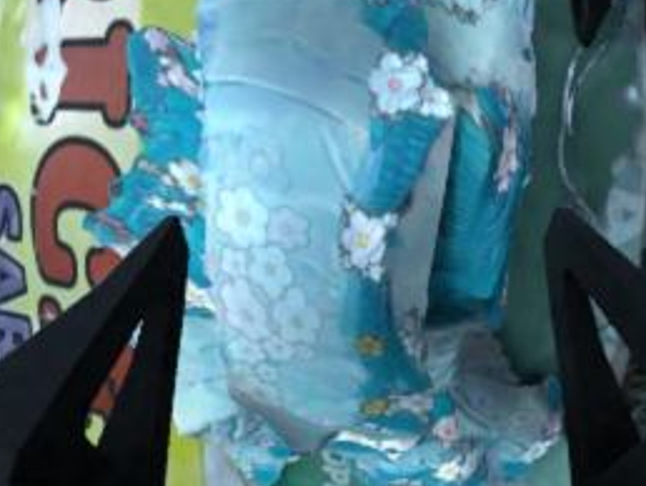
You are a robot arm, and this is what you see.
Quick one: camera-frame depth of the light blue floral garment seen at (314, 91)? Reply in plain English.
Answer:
I'd say 19.6 centimeters.
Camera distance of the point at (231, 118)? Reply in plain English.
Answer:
I'd estimate 20.4 centimeters.
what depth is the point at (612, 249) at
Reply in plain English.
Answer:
About 10.3 centimeters from the camera.
